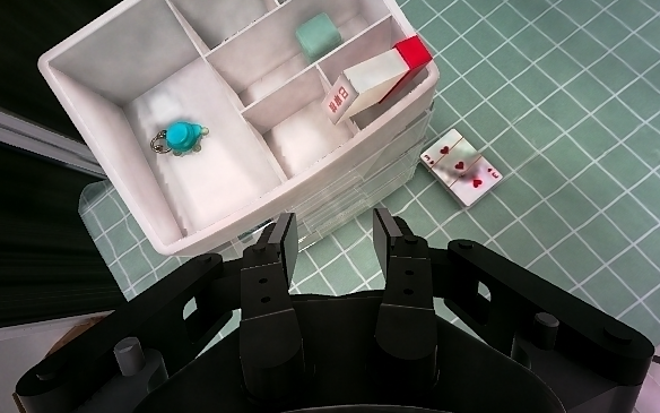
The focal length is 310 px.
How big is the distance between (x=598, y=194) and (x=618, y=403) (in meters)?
0.380

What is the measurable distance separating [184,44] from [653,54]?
1.729ft

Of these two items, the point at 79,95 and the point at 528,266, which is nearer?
the point at 79,95

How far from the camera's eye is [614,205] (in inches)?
13.44

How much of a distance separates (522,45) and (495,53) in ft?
0.115

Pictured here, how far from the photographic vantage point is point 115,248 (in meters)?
0.447

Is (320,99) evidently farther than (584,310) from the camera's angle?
Yes

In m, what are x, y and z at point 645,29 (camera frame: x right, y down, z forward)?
(0.396, -0.220, 0.373)

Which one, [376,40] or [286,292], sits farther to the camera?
[376,40]

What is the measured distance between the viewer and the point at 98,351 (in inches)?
2.86

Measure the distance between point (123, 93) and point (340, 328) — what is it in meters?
0.265

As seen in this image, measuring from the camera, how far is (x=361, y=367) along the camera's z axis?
0.211ft

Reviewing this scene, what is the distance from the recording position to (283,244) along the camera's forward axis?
4.86 inches

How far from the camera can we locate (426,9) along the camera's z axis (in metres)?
0.432

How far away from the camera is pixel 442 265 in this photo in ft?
0.354

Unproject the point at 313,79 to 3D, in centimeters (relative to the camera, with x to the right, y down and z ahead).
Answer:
(-1.0, -8.5, 20.8)

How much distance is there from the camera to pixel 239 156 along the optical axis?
0.759 feet
